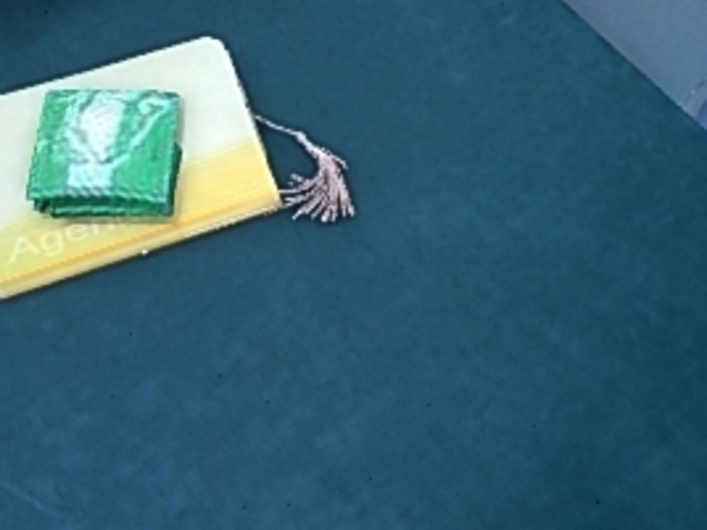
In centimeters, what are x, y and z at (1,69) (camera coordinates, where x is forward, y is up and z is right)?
(55.5, 14.4, -27.4)

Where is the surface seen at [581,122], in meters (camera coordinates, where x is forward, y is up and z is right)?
(0.488, 0.105, 0.181)

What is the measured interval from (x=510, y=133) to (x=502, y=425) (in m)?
0.230

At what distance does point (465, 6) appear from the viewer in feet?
1.793

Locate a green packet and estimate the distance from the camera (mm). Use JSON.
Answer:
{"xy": [130, 148], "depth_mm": 471}

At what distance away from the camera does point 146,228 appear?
0.472 metres

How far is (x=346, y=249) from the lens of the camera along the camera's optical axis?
0.459 meters

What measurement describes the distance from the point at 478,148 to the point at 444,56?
8.9cm

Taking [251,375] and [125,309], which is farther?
[125,309]

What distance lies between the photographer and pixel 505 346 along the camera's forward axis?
16.30 inches

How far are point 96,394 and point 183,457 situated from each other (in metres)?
0.077

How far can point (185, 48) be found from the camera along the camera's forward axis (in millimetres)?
520

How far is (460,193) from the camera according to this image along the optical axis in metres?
0.470

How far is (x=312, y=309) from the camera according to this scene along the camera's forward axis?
1.443 feet

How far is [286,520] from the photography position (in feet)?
1.234

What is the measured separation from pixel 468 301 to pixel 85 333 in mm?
271
